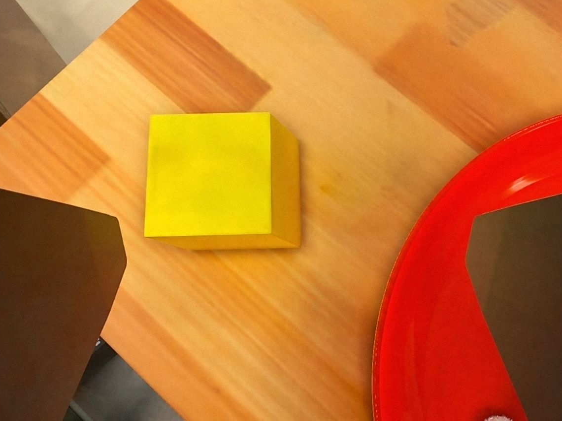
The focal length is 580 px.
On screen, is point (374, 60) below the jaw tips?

No.

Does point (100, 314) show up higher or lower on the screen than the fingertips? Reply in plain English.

In the photo, point (100, 314) appears lower than the fingertips.

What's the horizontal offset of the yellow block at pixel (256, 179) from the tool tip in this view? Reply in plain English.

0.5 inches to the left to line up with the yellow block at pixel (256, 179).

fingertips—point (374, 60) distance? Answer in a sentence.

I'd put it at 5.1 inches.

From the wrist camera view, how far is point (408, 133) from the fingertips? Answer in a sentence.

It's 4.5 inches.

